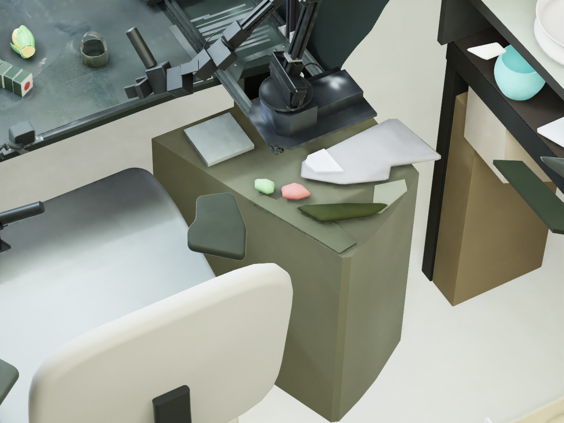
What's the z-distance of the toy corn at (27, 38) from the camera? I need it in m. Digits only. 3.74
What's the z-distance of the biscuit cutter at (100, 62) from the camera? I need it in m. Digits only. 3.75
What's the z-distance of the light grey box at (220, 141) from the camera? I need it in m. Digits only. 3.87
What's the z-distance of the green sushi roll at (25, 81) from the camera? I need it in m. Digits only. 3.68
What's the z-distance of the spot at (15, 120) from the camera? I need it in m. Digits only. 3.65
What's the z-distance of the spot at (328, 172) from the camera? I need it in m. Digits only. 3.81
